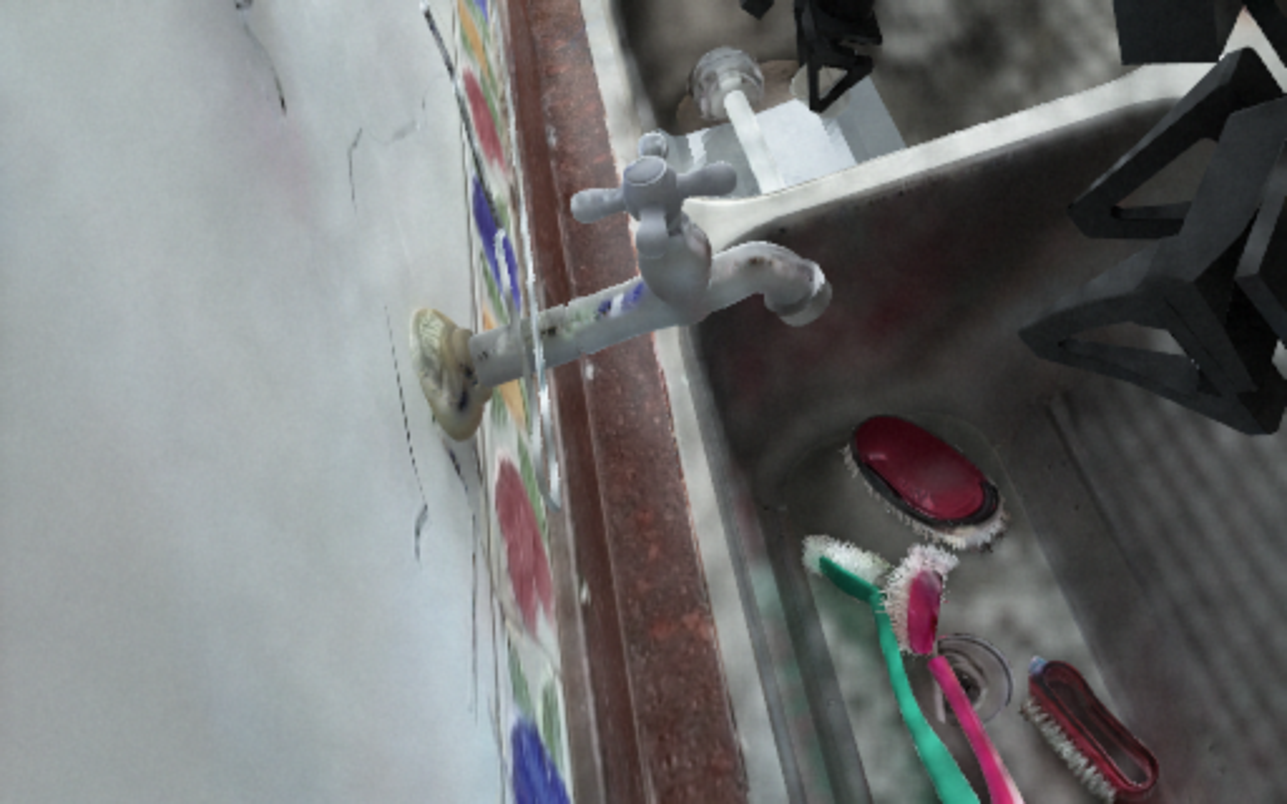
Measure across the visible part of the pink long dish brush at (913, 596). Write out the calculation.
True span ≈ 7.4 cm
Edge pixels: (899, 648), (927, 548)
Span in the image = √((927 − 899)² + (648 − 548)²) = 104 px
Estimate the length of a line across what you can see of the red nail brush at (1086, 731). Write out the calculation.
True span ≈ 4.5 cm
Edge pixels: (1058, 757), (1110, 711)
Span in the image = √((1110 − 1058)² + (757 − 711)²) = 69 px
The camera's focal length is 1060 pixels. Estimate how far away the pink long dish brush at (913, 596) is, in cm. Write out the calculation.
Distance = focal length × true span / span in the image = 1060 × 7.4 / 104 = 75.4 cm
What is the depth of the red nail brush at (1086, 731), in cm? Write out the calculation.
Distance = focal length × true span / span in the image = 1060 × 4.5 / 69 = 69.1 cm
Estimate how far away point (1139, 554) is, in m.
0.717
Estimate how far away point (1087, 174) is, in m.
0.754
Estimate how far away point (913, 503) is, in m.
0.801
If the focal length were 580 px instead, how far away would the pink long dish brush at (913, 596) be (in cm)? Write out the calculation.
Distance = focal length × true span / span in the image = 580 × 7.4 / 104 = 41.3 cm
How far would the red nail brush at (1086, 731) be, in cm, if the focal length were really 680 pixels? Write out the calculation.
Distance = focal length × true span / span in the image = 680 × 4.5 / 69 = 44.3 cm
